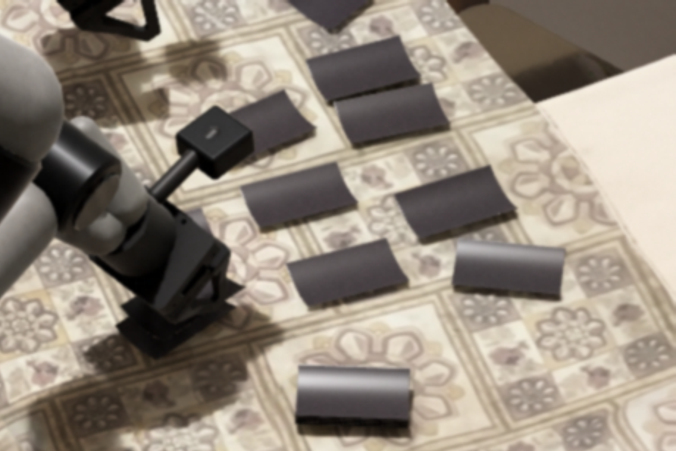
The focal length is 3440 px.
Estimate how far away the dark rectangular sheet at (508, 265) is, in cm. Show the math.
Real size ≈ 8.1 cm
Edges: (455, 261), (562, 271)
Apparent size = √((562 − 455)² + (271 − 261)²) = 107 px
Distance = focal length × real size ÷ apparent size = 3440 × 8.1 ÷ 107 = 260.4 cm
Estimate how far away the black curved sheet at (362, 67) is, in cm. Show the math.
Real size ≈ 8.0 cm
Edges: (314, 80), (408, 56)
Apparent size = √((408 − 314)² + (80 − 56)²) = 97 px
Distance = focal length × real size ÷ apparent size = 3440 × 8.0 ÷ 97 = 283.7 cm
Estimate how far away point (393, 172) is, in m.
2.667
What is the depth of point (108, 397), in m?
2.512
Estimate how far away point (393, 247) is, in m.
2.613
